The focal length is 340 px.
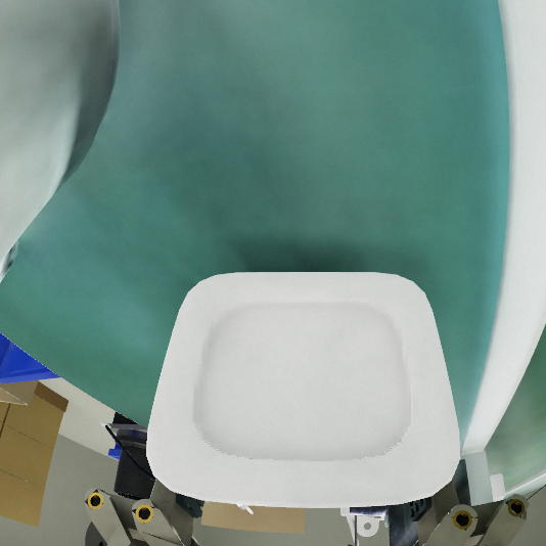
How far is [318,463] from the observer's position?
0.240 ft

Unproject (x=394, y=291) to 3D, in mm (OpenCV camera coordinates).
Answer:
(42, 6, 110)

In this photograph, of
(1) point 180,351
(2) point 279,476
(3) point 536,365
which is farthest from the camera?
(3) point 536,365

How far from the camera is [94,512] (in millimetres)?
74

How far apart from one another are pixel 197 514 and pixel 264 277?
0.089 metres

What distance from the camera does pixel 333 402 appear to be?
89mm

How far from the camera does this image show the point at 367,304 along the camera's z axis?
0.111m

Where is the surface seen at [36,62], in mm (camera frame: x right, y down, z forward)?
(-40, -35, 39)

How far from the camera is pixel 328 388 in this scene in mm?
92

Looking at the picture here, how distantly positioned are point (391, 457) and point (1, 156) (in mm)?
103

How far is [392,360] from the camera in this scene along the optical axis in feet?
0.314

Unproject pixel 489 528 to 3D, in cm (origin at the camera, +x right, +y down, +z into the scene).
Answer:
(5.7, 7.0, 5.8)

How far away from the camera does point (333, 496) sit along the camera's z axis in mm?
67

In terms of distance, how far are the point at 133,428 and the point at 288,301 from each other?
1.970 ft

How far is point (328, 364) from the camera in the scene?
0.098 metres

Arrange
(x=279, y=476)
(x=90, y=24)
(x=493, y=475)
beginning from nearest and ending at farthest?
(x=90, y=24)
(x=279, y=476)
(x=493, y=475)

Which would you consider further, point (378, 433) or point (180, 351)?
point (180, 351)

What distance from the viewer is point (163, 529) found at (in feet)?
0.233

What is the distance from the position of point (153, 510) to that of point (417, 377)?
8.7 centimetres

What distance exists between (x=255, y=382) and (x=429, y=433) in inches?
2.06

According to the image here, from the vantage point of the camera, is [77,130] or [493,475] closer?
[77,130]

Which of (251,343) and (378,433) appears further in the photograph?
(251,343)
